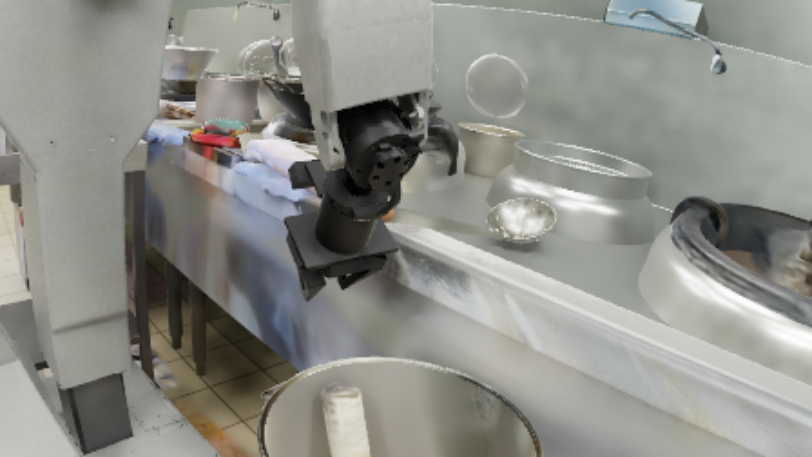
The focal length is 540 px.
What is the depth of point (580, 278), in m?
0.871
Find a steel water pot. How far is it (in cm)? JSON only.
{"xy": [604, 202], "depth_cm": 107.9}
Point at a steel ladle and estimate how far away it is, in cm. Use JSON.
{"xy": [517, 227], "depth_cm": 101.2}
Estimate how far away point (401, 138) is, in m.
0.424
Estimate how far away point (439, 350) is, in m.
0.710
